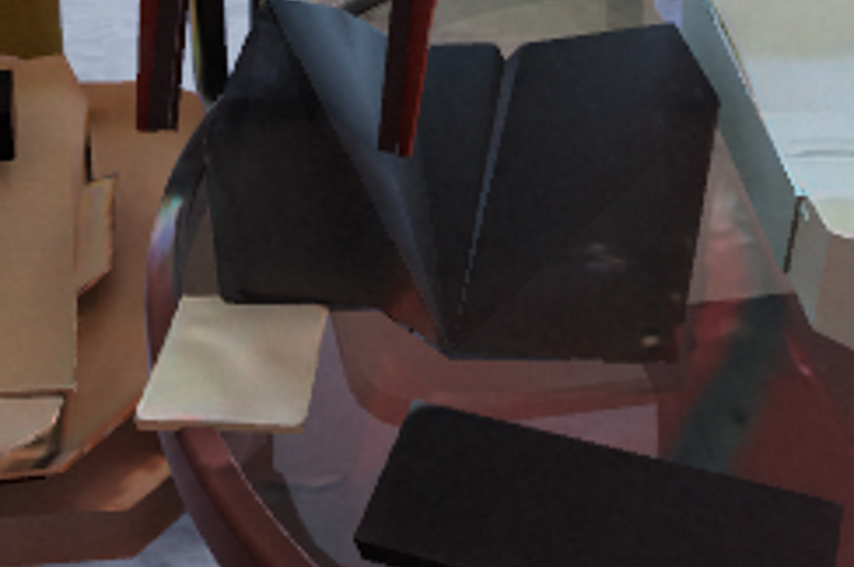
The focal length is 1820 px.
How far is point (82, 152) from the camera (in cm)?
104.3
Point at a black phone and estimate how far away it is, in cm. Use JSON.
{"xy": [694, 530], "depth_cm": 64.9}
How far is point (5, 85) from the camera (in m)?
1.014
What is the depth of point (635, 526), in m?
0.648
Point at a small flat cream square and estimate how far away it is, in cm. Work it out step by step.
Pixel: (232, 344)
Edges: (158, 360), (314, 375)
Size in the image = √((314 − 158)² + (375 − 360)²) = 157 px
Physical size ≈ 6.1 cm
Depth = focal length × physical size ÷ size in the image = 1820 × 6.1 ÷ 157 = 70.7 cm
